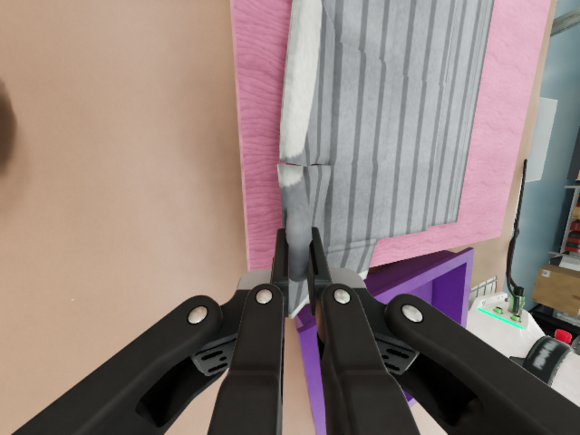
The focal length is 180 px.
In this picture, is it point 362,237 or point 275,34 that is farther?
point 362,237

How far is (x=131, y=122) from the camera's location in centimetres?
17.7

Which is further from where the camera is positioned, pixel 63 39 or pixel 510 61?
pixel 510 61

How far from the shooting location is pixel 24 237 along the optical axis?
6.43 inches

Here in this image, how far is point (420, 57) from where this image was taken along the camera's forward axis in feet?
0.558

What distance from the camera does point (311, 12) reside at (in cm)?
9.0

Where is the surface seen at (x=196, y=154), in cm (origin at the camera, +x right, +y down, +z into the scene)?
(-10.6, -7.1, 20.1)

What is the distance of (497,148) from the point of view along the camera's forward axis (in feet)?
0.884

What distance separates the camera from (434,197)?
227mm

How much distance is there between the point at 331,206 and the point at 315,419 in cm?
31.9

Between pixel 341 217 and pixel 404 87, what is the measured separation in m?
0.138

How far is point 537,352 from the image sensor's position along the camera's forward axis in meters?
0.371

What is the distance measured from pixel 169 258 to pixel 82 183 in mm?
107

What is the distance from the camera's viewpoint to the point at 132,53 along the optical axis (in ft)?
0.554

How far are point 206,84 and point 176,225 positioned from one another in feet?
0.519

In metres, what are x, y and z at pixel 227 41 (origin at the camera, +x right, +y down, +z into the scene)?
(-0.067, -0.191, 0.194)

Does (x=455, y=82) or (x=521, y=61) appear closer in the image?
(x=455, y=82)
